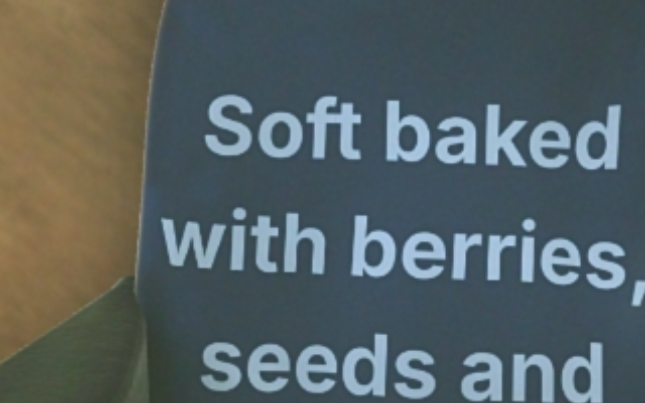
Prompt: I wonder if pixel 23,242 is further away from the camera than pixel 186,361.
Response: Yes

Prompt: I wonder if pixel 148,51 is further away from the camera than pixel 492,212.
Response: Yes

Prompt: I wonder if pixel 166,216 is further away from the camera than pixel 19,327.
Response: No

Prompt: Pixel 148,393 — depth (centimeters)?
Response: Approximately 11.4 centimetres

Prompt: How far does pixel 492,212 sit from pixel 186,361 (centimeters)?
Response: Approximately 3.1 centimetres

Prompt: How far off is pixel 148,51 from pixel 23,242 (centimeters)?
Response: Approximately 2.6 centimetres

